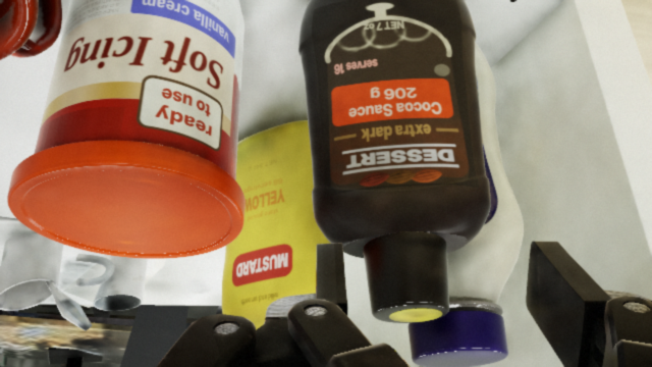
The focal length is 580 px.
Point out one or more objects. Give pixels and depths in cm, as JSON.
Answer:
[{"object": "light grey utensil", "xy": [63, 302], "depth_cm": 71.0}, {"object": "dark bottle", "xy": [414, 150], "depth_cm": 22.8}]

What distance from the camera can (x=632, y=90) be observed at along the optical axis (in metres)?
0.269

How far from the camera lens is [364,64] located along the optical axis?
252 mm

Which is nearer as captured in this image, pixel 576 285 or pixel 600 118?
pixel 576 285

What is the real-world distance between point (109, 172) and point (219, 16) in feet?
0.297

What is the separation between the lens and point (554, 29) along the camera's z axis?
0.293m

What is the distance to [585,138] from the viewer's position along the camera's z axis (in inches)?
10.35

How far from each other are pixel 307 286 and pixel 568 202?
0.143 meters

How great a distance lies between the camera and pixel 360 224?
0.216m

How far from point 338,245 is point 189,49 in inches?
4.57

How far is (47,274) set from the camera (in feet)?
2.338

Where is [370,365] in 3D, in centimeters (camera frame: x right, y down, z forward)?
(0.7, 3.0, 9.7)

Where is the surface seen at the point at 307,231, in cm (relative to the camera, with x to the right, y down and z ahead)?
(-1.1, 2.8, 33.9)

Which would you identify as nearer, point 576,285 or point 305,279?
point 576,285

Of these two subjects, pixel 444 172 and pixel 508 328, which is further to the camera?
pixel 508 328

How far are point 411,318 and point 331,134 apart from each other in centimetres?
8.0

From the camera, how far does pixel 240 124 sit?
384 millimetres

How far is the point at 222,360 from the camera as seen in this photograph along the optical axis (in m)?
0.107
